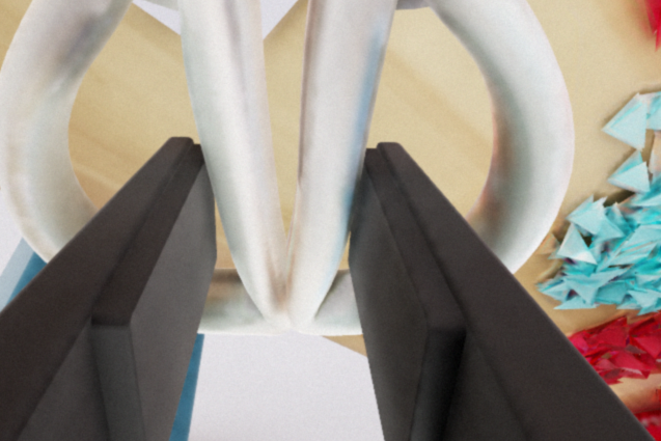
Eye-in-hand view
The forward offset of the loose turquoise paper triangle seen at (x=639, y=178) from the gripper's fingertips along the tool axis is 11.1 cm.
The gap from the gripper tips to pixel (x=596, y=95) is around 15.9 cm.
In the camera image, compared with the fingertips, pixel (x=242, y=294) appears lower.
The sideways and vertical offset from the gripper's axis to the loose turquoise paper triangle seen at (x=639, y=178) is 15.5 cm right and 4.6 cm down.
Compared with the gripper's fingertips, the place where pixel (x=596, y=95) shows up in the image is higher.
